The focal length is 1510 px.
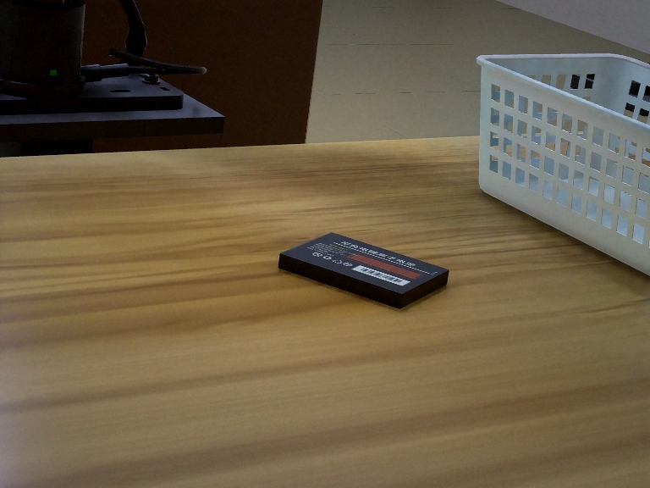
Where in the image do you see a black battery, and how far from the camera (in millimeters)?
(341, 267), 756 millimeters

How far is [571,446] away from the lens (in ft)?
2.02

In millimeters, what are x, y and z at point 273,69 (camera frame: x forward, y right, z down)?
(1672, -57, -193)

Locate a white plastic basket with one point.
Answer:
[575,207]

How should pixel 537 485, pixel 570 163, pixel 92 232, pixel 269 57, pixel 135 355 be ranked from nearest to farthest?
pixel 537 485 < pixel 135 355 < pixel 92 232 < pixel 570 163 < pixel 269 57

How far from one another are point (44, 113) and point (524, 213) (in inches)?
12.48

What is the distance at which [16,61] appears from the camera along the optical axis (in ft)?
3.19

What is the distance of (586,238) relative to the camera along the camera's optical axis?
2.836 ft

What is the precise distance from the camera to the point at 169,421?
59.0cm

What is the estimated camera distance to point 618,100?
983mm

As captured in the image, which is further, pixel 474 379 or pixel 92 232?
pixel 92 232

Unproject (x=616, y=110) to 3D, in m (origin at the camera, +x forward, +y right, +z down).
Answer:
(0.984, 0.189, -0.087)

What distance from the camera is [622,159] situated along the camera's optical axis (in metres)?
0.83

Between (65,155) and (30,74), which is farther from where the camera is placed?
(30,74)

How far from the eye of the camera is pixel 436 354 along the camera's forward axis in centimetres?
68.7

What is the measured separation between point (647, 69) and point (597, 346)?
298 mm

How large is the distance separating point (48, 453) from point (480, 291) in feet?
0.95

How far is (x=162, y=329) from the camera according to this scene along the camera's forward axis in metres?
0.67

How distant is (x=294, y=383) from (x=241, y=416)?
43 mm
